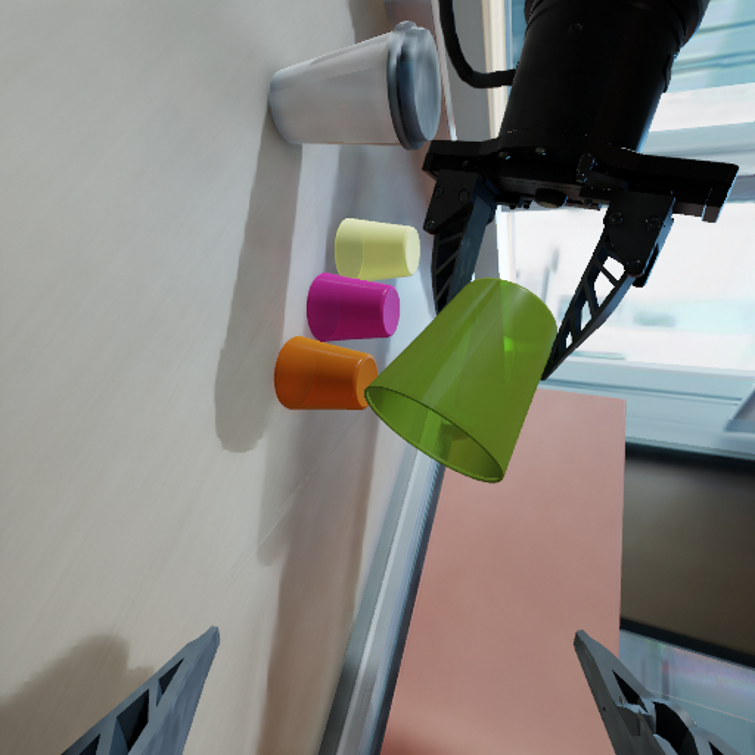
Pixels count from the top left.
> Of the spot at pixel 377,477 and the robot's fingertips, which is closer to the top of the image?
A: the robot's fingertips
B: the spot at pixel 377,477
B
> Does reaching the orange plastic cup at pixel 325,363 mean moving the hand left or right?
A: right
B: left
B
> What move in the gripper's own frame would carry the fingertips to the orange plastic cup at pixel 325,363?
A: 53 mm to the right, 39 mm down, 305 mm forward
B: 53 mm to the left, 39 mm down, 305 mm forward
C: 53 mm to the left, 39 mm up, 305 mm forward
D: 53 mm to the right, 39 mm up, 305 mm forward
B
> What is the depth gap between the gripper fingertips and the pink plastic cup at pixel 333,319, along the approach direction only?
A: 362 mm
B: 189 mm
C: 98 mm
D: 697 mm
A
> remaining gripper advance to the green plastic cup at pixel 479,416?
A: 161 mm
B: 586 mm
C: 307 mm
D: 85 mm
D
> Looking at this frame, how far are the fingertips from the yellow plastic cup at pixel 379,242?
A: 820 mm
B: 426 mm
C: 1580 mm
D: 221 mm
B
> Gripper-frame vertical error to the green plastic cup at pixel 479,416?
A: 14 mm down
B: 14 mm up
B
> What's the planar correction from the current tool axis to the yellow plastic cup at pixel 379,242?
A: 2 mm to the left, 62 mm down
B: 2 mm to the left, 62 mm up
B
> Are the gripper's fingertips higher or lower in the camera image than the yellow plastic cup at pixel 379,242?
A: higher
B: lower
B
